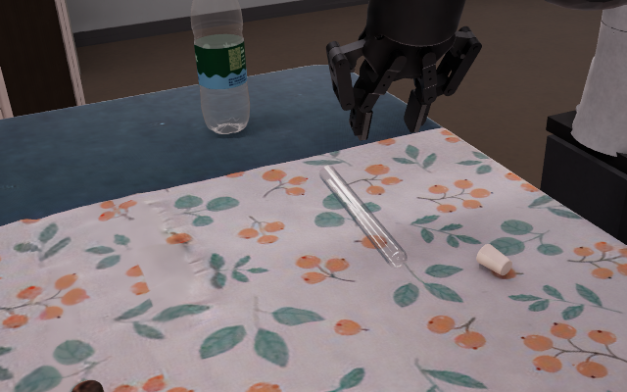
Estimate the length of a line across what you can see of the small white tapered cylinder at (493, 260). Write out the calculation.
Actual size ≈ 3.2 cm
Edges: (479, 249), (508, 272)
Size in pixels = √((508 - 479)² + (272 - 249)²) = 37 px
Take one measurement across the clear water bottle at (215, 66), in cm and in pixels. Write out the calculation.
Actual size ≈ 6.2 cm
Edges: (197, 68), (245, 64)
Size in pixels = √((245 - 197)² + (68 - 64)²) = 48 px
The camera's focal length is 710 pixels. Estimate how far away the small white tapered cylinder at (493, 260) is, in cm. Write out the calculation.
Distance from the camera = focal length · actual size / size in pixels = 710 · 3.2 / 37 = 61.4 cm
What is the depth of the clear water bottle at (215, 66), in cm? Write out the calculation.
Distance from the camera = focal length · actual size / size in pixels = 710 · 6.2 / 48 = 91.7 cm
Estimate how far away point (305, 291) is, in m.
0.635
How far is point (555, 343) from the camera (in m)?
0.564
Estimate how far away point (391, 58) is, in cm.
58.6
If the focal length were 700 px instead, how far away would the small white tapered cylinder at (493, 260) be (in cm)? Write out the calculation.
Distance from the camera = focal length · actual size / size in pixels = 700 · 3.2 / 37 = 60.5 cm
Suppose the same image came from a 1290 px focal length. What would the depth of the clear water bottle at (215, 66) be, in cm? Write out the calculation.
Distance from the camera = focal length · actual size / size in pixels = 1290 · 6.2 / 48 = 166.6 cm
